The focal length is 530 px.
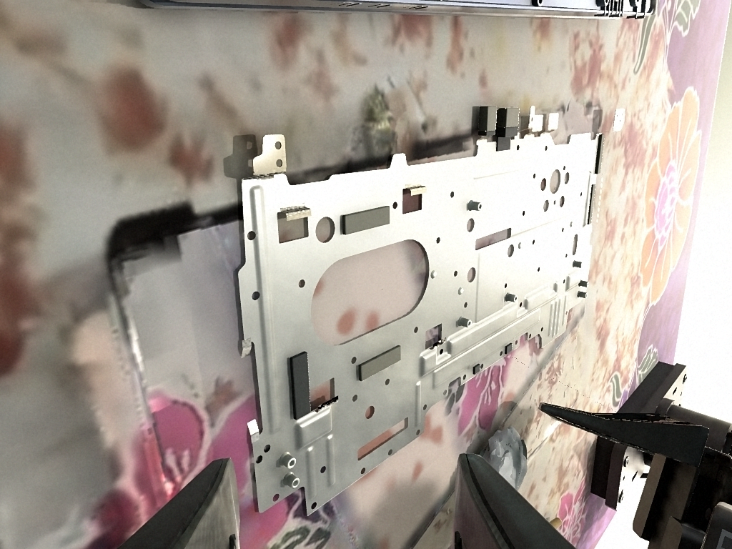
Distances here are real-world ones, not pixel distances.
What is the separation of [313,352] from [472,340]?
0.352 feet

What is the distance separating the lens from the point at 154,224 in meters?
0.137

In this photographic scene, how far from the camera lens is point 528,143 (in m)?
0.272

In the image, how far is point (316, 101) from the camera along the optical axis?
168 mm

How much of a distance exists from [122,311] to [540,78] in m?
0.230

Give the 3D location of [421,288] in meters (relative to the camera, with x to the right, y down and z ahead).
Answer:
(0.024, 0.006, 0.231)

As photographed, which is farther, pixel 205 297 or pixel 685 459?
pixel 685 459

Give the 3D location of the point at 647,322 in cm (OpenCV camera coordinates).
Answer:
(28.0, 4.8, 52.7)

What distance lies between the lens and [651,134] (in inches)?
16.54

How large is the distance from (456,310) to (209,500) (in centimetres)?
18.9

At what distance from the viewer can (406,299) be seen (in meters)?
0.224

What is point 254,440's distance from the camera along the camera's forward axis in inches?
6.89

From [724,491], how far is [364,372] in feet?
0.662

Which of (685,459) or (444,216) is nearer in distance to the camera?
(444,216)

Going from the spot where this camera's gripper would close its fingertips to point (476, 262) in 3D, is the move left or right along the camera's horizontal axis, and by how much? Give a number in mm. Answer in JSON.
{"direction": "right", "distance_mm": 58}

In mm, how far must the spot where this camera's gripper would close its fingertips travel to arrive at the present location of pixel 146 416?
78

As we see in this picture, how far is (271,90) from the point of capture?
155 mm

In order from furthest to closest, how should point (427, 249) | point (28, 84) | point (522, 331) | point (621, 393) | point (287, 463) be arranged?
point (621, 393), point (522, 331), point (427, 249), point (287, 463), point (28, 84)

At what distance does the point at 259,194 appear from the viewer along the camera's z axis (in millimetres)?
157

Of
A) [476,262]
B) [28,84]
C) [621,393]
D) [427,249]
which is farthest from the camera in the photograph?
[621,393]

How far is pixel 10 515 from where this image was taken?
4.94 inches

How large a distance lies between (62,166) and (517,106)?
0.208 meters

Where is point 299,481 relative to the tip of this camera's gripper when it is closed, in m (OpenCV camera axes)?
(-0.020, 0.036, 0.097)

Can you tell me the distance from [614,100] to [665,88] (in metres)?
0.109

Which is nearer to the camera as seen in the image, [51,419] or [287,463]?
[51,419]

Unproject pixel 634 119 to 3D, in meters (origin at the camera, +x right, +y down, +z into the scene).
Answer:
(0.195, -0.112, 0.385)

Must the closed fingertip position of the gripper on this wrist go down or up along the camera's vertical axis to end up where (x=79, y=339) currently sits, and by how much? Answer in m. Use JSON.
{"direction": "up", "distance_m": 0.022}
